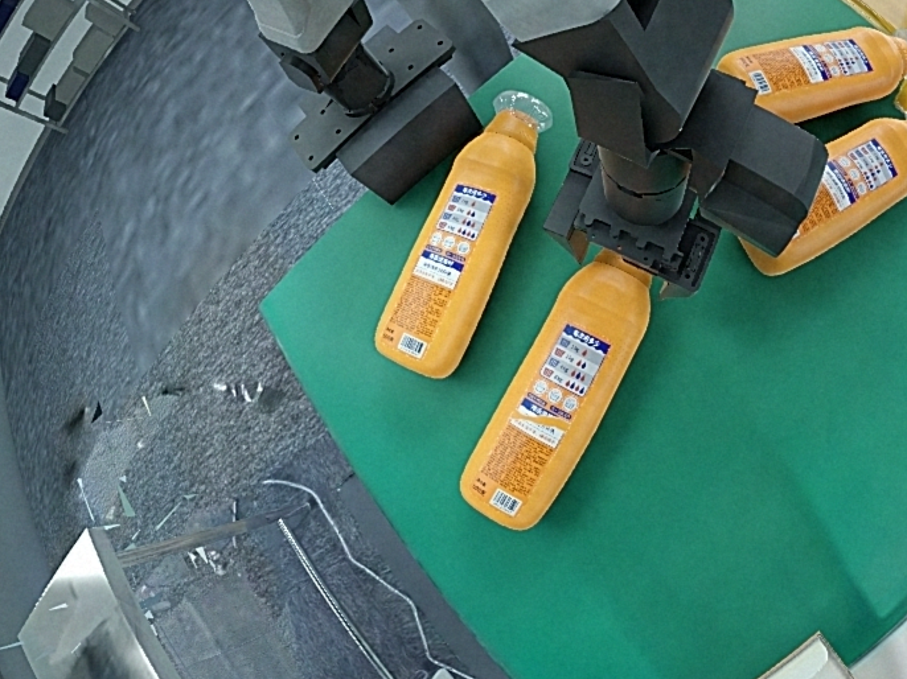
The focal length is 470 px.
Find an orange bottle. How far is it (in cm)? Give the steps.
Pixel: (594, 322)
Opposite edges: (519, 367), (604, 413)
Span in pixels = √((604 - 519)² + (413 - 367)²) = 97 px
Real span ≈ 8.3 cm
Distance from the camera = focal length × real span / span in pixels = 470 × 8.3 / 97 = 40.2 cm
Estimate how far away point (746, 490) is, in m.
0.362
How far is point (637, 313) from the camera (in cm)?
36.3
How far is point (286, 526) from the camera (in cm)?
123.4
